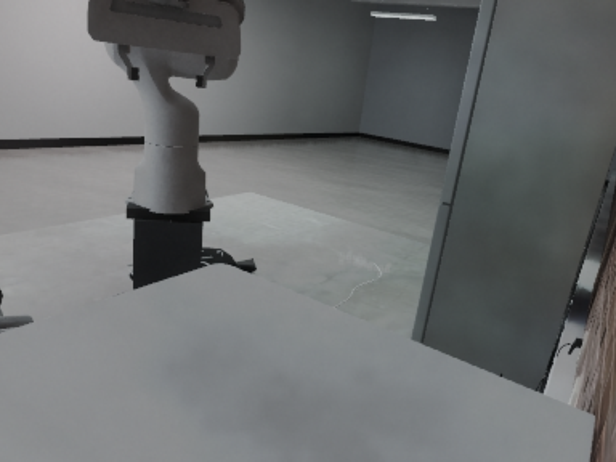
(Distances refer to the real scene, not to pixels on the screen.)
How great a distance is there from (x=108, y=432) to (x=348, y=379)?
0.253m

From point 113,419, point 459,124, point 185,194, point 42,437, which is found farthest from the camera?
point 459,124

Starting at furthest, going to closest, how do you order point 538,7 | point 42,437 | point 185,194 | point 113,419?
point 538,7, point 185,194, point 113,419, point 42,437

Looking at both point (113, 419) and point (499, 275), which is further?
point (499, 275)

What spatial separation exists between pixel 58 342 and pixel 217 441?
248 millimetres

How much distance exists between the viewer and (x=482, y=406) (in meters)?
0.517

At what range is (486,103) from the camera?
166.8 cm

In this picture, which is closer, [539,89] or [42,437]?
[42,437]

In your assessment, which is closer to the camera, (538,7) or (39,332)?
(39,332)

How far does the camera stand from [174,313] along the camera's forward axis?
64.9cm

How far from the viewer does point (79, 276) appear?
2369 millimetres

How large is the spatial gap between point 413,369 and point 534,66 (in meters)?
1.395

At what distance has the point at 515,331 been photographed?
1763mm

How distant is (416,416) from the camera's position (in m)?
0.491

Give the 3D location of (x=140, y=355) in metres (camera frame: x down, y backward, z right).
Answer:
(0.143, -0.550, -0.191)

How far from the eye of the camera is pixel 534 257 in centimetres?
167.3

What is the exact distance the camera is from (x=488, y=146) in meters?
1.693

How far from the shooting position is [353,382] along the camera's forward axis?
53.8 cm

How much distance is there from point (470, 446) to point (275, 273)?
223.5 centimetres

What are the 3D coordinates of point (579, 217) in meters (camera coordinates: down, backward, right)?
(-0.047, -1.564, 0.953)

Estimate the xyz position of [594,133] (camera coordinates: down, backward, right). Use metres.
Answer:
(-0.325, -1.494, 0.961)

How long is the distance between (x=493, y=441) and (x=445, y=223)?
144.6cm

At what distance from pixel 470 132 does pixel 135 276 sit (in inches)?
50.77
